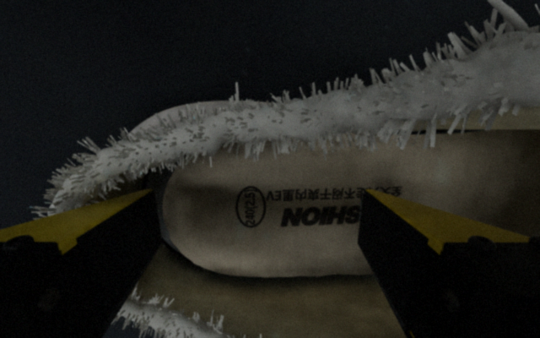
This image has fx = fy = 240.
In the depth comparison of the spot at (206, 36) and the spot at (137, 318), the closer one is the spot at (137, 318).
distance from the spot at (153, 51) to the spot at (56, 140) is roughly 58 mm
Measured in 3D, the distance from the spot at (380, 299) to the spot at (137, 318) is 88 mm.
